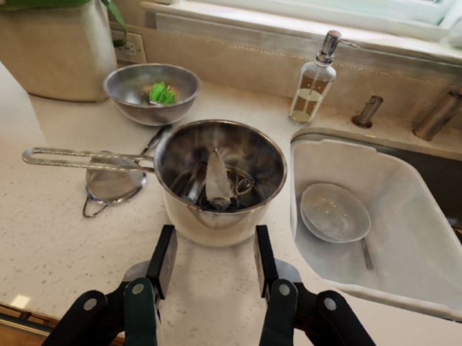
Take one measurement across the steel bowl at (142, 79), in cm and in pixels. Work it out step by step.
Physical size: about 17.3 cm
Edges: (106, 94), (198, 94)
Size in pixels = 198 - 106 = 92 px
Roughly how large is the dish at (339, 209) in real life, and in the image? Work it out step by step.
Physical size: about 17.6 cm
Edges: (301, 213), (368, 213)
Size in pixels = 368 - 301 = 67 px
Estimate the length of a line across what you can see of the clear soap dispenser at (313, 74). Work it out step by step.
Physical size: about 7.5 cm
Edges: (302, 67), (330, 86)
Size in pixels = sqrt((330 - 302)^2 + (86 - 67)^2) = 34 px
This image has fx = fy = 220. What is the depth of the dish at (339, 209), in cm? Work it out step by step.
Depth = focal length * physical size / size in pixels = 220 * 17.6 / 67 = 57.8 cm
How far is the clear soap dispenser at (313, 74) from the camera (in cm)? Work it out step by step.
Depth = focal length * physical size / size in pixels = 220 * 7.5 / 34 = 48.5 cm
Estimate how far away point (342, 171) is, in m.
0.59
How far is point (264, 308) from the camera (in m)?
0.27
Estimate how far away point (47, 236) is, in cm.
29.9
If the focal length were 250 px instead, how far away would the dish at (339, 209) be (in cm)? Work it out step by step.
Depth = focal length * physical size / size in pixels = 250 * 17.6 / 67 = 65.7 cm
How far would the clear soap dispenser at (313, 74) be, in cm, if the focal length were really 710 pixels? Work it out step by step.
Depth = focal length * physical size / size in pixels = 710 * 7.5 / 34 = 156.6 cm
